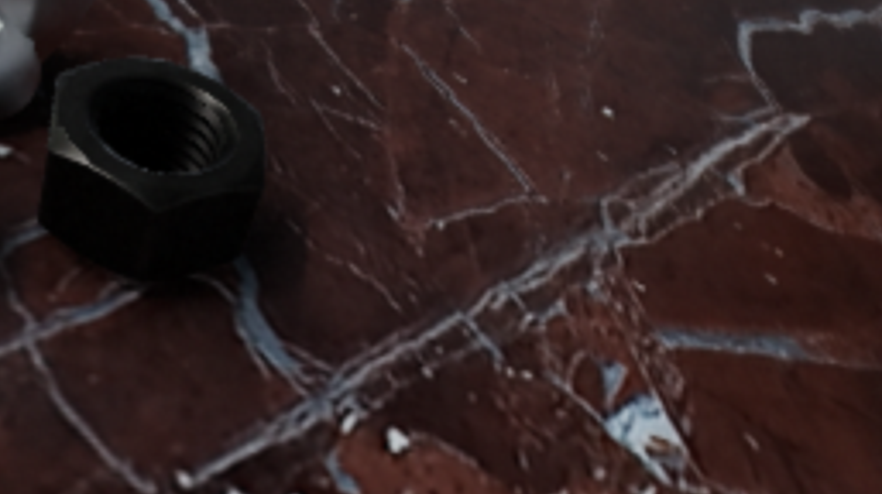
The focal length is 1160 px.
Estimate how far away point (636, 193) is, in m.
0.170
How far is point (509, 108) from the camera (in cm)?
17.5
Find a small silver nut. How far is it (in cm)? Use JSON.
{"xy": [8, 73], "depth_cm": 13.6}
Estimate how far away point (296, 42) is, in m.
0.171
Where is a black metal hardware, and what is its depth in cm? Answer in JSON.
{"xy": [166, 114], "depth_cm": 13.5}
